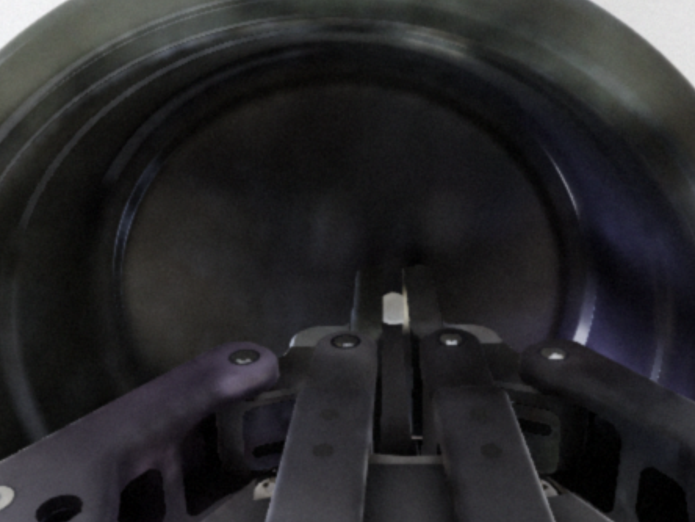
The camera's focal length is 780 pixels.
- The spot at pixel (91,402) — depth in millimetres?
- around 203 mm
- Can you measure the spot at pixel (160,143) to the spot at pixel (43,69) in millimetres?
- around 57 mm
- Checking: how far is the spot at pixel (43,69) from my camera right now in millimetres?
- around 129 mm
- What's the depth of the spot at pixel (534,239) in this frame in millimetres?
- around 193 mm
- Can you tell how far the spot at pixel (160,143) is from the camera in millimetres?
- around 187 mm
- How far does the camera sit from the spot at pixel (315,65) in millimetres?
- around 178 mm
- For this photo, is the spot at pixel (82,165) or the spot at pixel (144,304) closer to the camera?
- the spot at pixel (82,165)
